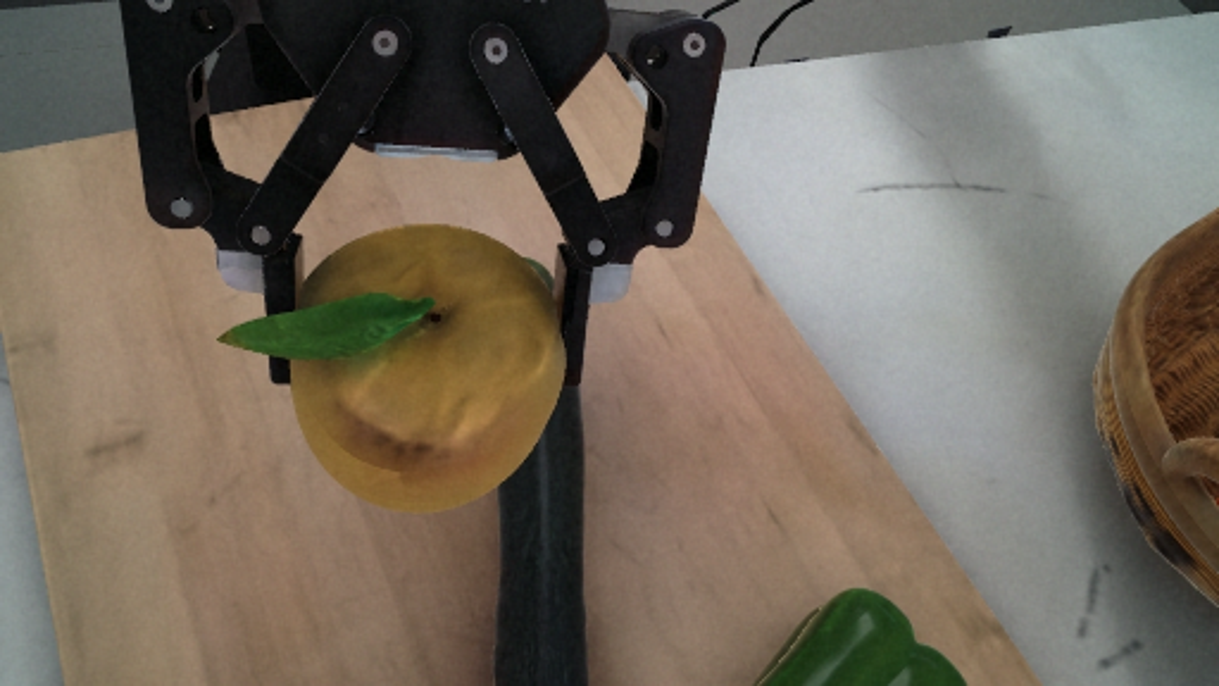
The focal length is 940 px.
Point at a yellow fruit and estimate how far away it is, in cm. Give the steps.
Pixel: (396, 348)
Endpoints: (312, 449), (533, 266)
Size in pixels = sqrt((533 - 312)^2 + (449 - 266)^2) = 287 px
True size: about 7.7 cm
Depth = focal length * true size / size in pixels = 940 * 7.7 / 287 = 25.2 cm
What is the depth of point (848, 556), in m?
0.422
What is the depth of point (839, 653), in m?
0.330
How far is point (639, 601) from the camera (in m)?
0.394
